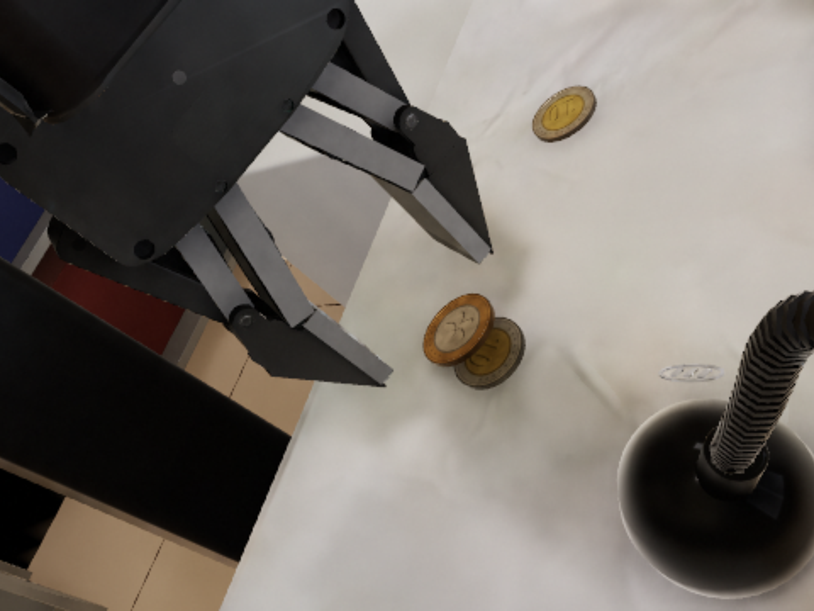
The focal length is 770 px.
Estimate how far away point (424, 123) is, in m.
0.213
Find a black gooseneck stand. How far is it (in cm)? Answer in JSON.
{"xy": [721, 525], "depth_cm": 16.0}
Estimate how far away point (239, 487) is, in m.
0.824
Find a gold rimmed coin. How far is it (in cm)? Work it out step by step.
Location: (465, 335)
Edge pixels: (429, 360), (489, 300)
Apparent size = sqrt((489 - 429)^2 + (360 - 300)^2) = 85 px
Real size ≈ 2.9 cm
Distance from the camera = focal length * real size / apparent size = 770 * 2.9 / 85 = 26.3 cm
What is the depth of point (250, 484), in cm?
83.4
